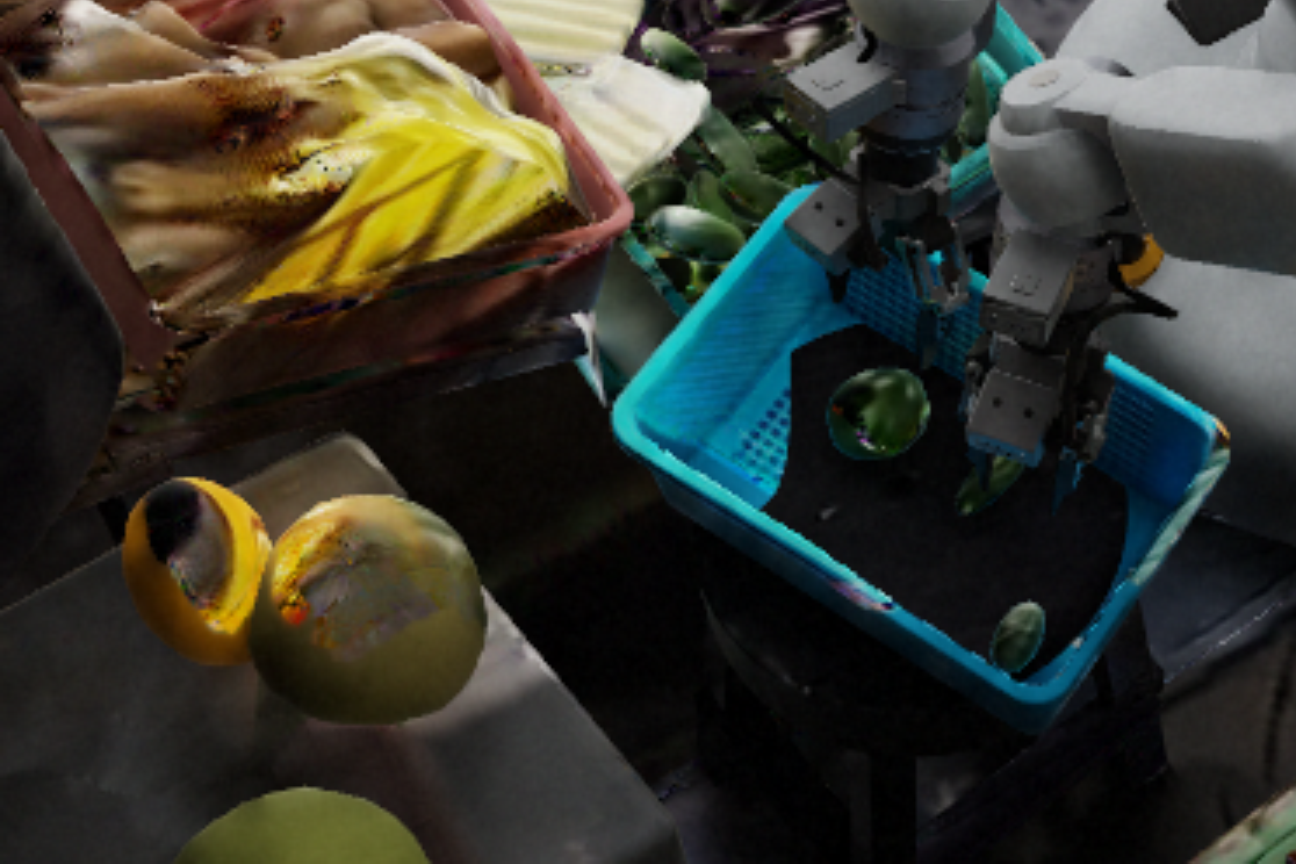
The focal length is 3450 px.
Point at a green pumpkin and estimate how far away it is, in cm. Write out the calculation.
Location: (398, 580)
Opposite edges: (255, 609), (486, 609)
Apparent span = 486 - 255 = 231 px
Actual span ~ 13.1 cm
Depth = focal length * actual span / apparent span = 3450 * 13.1 / 231 = 195.6 cm
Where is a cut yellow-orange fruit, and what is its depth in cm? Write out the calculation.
Location: (189, 555)
Opposite edges: (177, 651), (208, 480)
Apparent span = sqrt((208 - 177)**2 + (651 - 480)**2) = 174 px
Actual span ~ 10.1 cm
Depth = focal length * actual span / apparent span = 3450 * 10.1 / 174 = 200.3 cm
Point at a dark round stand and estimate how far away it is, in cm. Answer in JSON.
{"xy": [782, 653], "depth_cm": 230.5}
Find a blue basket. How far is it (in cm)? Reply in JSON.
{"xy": [681, 402], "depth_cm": 232.9}
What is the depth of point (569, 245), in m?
2.286
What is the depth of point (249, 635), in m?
1.982
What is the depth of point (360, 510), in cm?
198.4
